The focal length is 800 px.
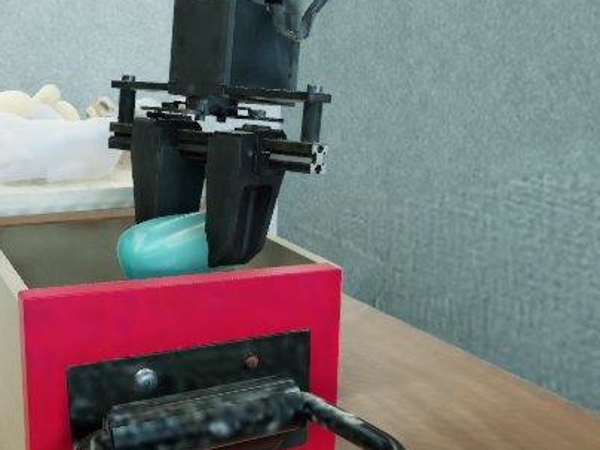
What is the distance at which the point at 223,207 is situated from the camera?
28.3cm

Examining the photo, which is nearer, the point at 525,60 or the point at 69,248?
the point at 69,248

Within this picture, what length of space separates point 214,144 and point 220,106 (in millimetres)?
19

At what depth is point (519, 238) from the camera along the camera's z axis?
1.384ft

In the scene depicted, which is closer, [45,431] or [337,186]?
[45,431]

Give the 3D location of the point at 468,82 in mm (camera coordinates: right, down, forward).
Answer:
(93, -79, 442)

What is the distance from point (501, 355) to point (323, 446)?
177mm

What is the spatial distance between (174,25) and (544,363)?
10.08 inches

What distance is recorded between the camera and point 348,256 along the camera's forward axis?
1.818 ft

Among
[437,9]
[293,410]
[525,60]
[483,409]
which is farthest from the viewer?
[437,9]

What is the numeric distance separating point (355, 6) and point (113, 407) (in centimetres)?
35.2

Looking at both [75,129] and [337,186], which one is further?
[337,186]

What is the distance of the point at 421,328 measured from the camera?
1.626 ft

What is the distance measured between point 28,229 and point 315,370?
14.2 centimetres

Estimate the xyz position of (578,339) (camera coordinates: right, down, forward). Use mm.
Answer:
(137, 56, 396)

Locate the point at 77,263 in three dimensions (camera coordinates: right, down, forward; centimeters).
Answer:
(-9.9, 1.7, 35.4)

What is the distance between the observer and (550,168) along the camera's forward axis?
0.400m

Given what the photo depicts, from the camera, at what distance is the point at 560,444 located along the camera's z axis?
0.345 metres

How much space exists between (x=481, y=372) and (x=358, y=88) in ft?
0.678

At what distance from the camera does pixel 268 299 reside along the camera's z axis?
271 mm

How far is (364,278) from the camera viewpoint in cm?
54.0

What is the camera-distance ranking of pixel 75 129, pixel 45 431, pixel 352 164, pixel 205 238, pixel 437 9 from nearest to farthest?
pixel 45 431
pixel 205 238
pixel 75 129
pixel 437 9
pixel 352 164

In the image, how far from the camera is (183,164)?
0.307 metres
